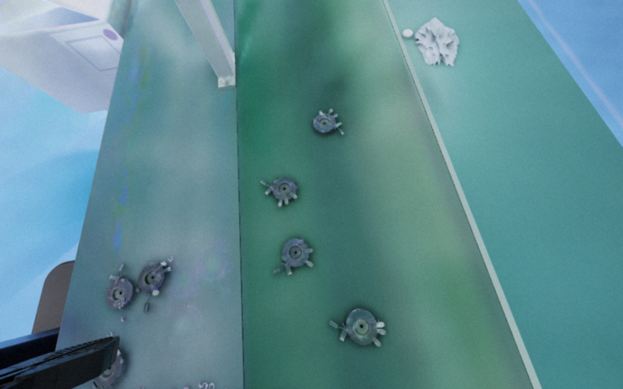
The scene depth at point [362, 220] is three hundred twenty-two millimetres.
Of the white post at [203, 14] and point [250, 30], the lower depth value goes to the white post at [203, 14].
The distance between the camera and point [564, 82] comes out to three hundred seventy-one millimetres.
Of point [381, 322] and point [219, 249], the one nearer the lens is point [381, 322].
Point [32, 47] has a depth from the camera of four hundred ninety-seven millimetres.
The distance between the camera and point [168, 214] comes out to three hundred forty-six millimetres.
A string stretched from the white post at [203, 14] to point [362, 220] would measure four hundred sixteen millimetres.
